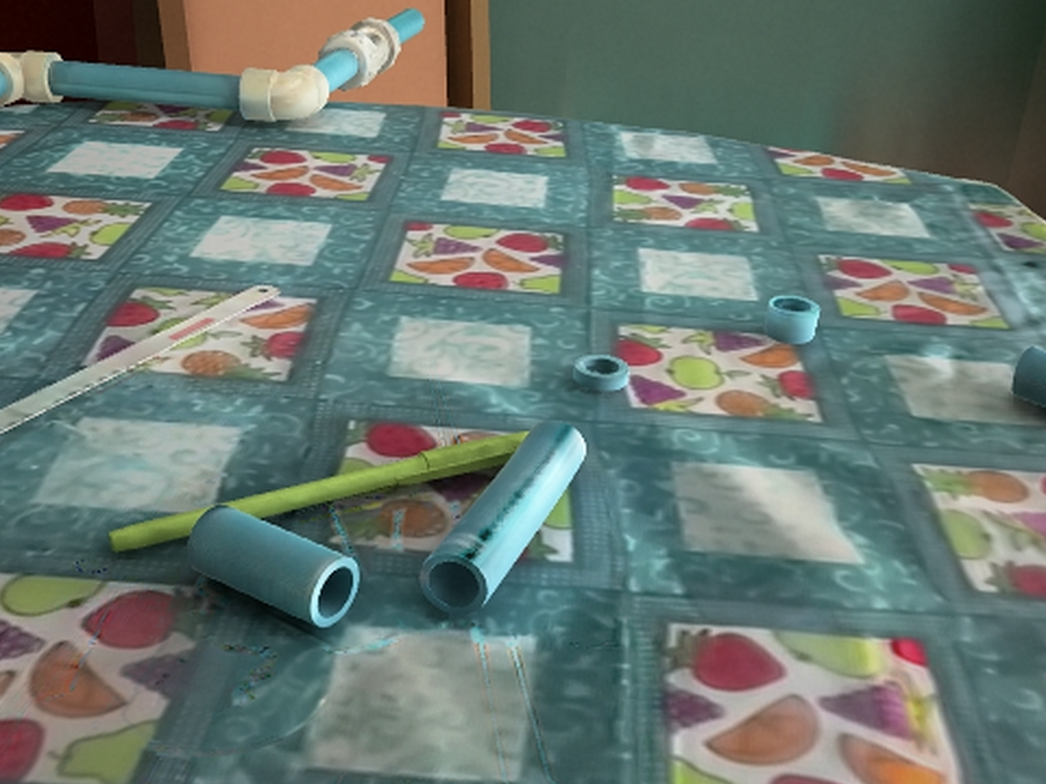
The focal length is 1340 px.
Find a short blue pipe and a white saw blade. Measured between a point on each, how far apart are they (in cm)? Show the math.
Short blue pipe: at (530, 478), depth ~ 41.6 cm
White saw blade: at (57, 395), depth ~ 48.3 cm
Offset in the image plane ~ 17.4 cm
Depth offset = 48.3 - 41.6 = 6.7 cm
Distance = sqrt(offset in the image plane**2 + depth offset**2) = sqrt(17.4**2 + 6.7**2) = 18.6 cm
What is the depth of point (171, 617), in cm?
37.6
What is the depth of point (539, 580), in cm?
40.5
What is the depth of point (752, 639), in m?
0.39
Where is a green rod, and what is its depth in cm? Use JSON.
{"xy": [273, 499], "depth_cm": 42.0}
